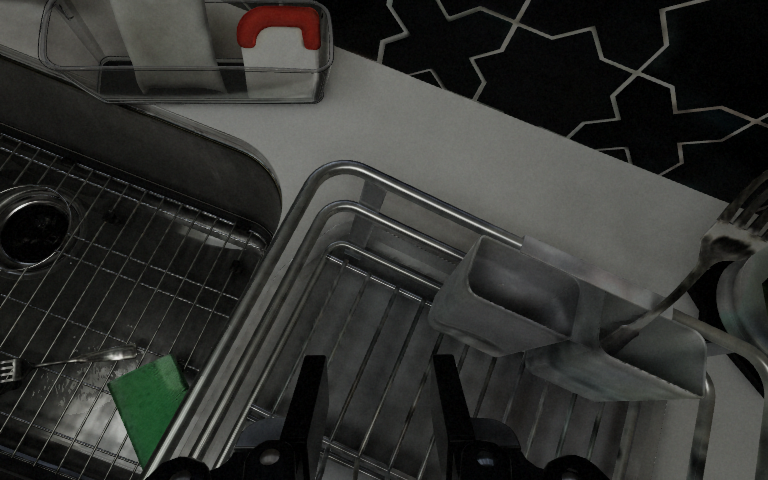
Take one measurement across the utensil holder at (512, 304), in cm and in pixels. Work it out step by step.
True size: about 16.2 cm
Edge pixels: (454, 270), (704, 383)
Apparent size = sqrt((704 - 454)^2 + (383 - 270)^2) = 274 px
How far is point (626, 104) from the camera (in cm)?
37.0
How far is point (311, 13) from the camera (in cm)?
36.9
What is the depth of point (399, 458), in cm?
32.8
